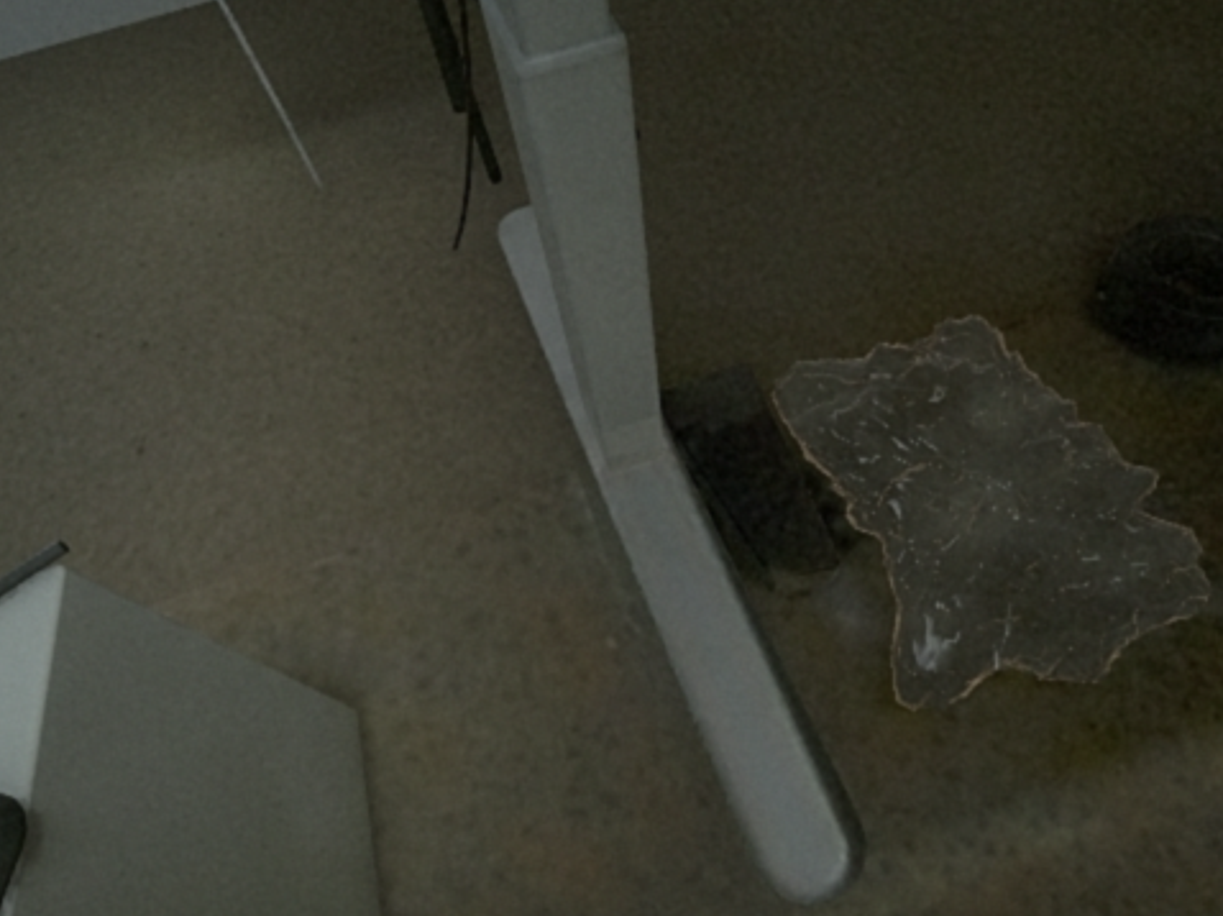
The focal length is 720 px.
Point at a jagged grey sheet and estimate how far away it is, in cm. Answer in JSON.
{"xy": [1060, 548], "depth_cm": 47.9}
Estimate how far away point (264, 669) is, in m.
0.43
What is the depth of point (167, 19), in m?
1.18
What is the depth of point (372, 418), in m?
0.70
